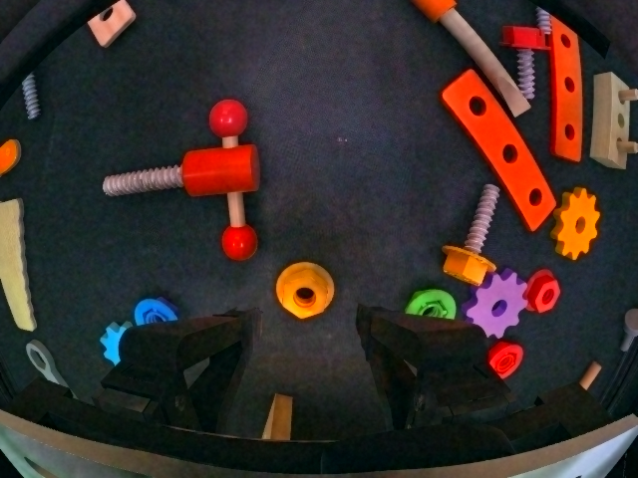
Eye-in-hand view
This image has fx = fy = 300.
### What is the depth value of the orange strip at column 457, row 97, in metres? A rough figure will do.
0.14

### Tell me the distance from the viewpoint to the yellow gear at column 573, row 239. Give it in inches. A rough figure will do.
6

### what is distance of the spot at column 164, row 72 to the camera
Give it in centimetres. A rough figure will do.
14

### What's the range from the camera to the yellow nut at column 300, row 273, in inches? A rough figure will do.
7

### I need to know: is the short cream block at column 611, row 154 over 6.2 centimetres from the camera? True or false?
True.

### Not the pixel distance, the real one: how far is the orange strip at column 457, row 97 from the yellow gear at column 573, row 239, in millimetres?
137

